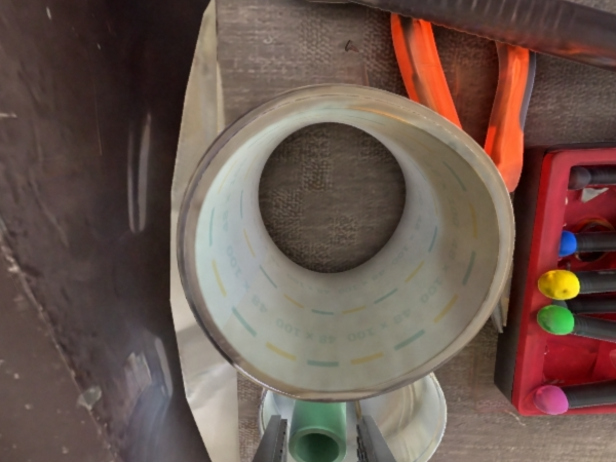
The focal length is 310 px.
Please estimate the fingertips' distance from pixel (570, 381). 14.5 cm
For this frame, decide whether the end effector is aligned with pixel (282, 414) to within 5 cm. Yes
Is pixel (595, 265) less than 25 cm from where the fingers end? Yes
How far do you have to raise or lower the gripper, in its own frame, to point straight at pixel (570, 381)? 1.6 cm up
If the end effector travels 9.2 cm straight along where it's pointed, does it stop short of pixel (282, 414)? No
